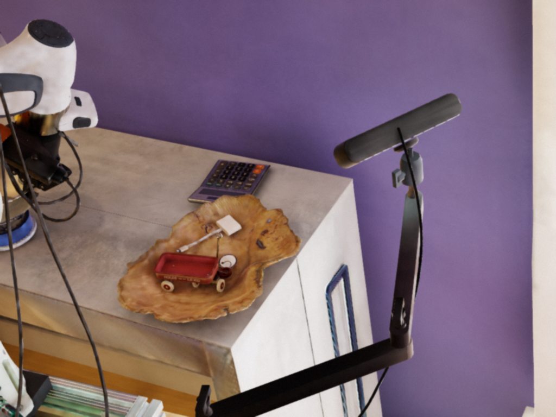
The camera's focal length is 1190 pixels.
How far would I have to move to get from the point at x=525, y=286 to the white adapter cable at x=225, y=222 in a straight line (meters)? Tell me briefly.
About 0.56 metres, straight-line.
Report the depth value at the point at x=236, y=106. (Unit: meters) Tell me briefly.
Looks like 2.17 metres.
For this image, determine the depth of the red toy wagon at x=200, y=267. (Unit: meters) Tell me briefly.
The depth is 1.90 metres.
